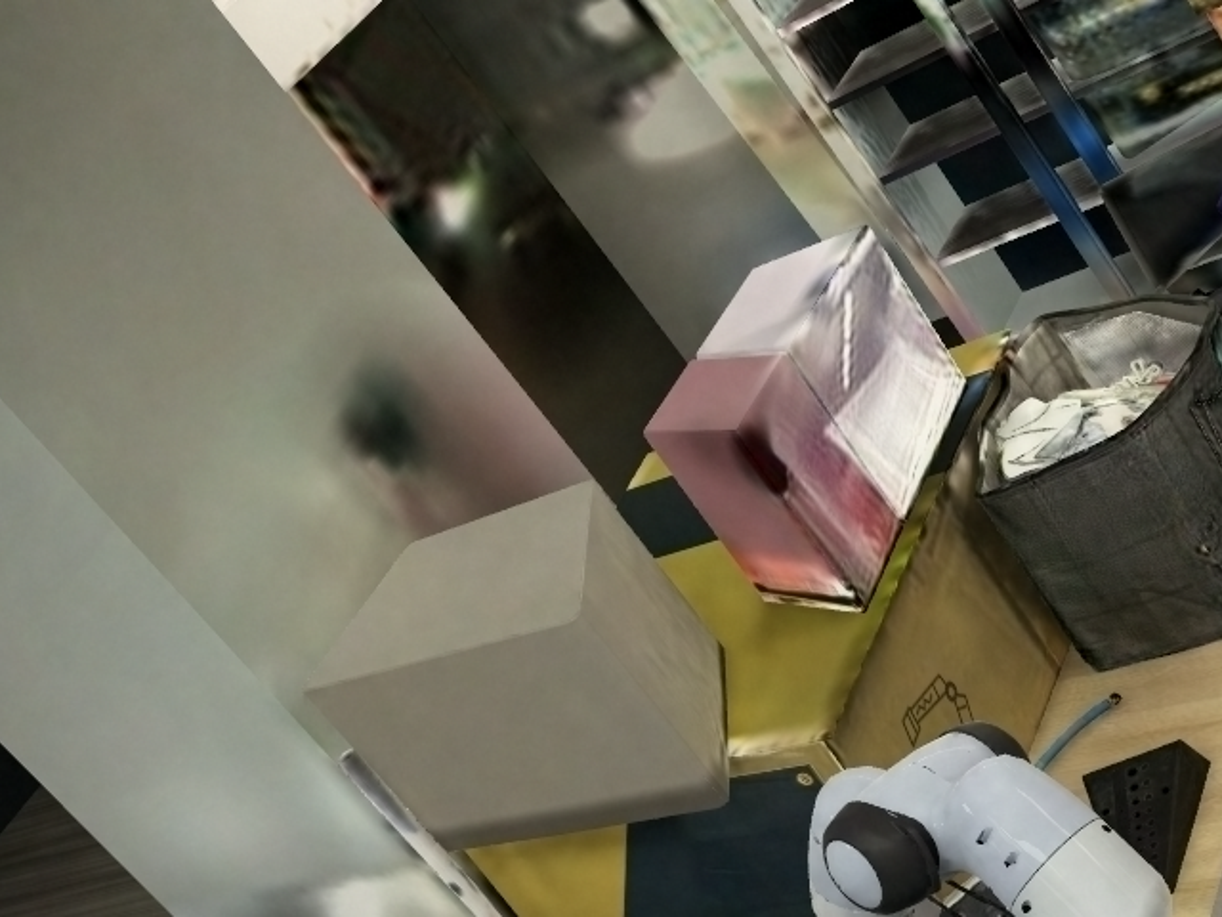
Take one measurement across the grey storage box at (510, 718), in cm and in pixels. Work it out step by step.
Actual span: about 44.5 cm
Edge pixels: (403, 802), (677, 588)
Span in pixels = sqrt((677 - 403)^2 + (802 - 588)^2) = 348 px
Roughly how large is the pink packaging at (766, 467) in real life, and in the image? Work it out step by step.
Actual span: about 39.2 cm
Edge pixels: (689, 361), (868, 606)
Span in pixels = sqrt((868 - 689)^2 + (606 - 361)^2) = 303 px
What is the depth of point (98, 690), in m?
2.771
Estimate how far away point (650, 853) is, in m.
2.573
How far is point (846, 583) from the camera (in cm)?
242.6
